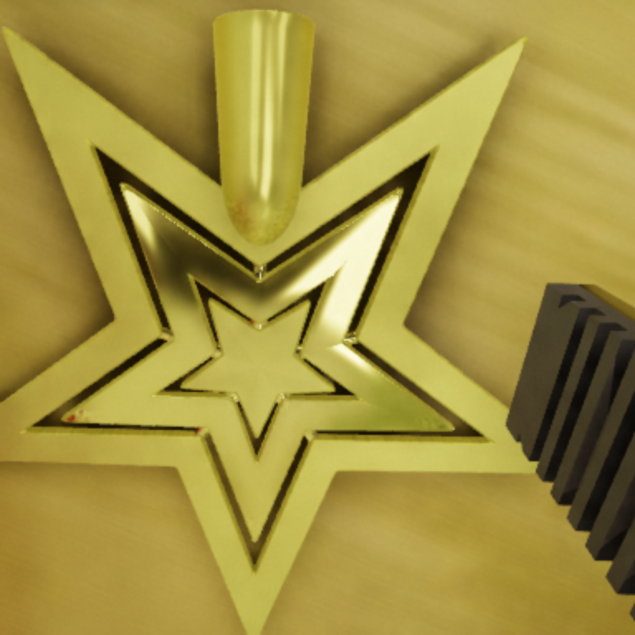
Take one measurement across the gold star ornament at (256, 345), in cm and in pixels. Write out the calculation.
Physical span ≈ 13.0 cm
Endpoints: (231, 598), (290, 11)
Span in the image = √((290 - 231)² + (598 - 11)²) = 590 px
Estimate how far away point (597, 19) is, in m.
0.096
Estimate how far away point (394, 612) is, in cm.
13.1
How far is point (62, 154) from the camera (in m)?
0.095
